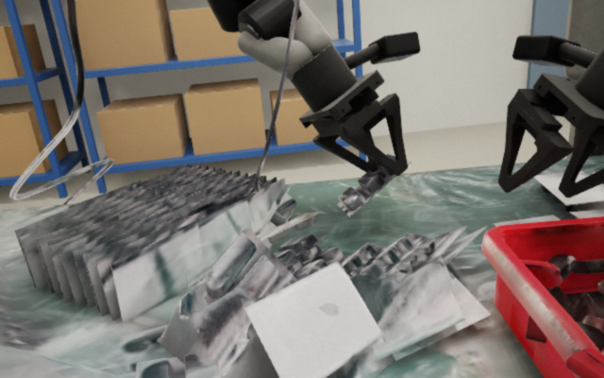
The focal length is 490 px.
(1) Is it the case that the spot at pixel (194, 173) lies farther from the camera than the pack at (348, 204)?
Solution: yes
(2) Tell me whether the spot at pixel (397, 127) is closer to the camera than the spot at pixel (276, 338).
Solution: no
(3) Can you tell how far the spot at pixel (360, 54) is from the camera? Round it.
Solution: 0.51 m
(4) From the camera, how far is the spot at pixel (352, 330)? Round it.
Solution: 0.35 m
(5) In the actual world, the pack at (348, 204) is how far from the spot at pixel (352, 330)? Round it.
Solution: 0.18 m
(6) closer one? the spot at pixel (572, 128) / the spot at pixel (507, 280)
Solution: the spot at pixel (507, 280)
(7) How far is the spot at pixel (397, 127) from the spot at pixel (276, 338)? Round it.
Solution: 0.26 m
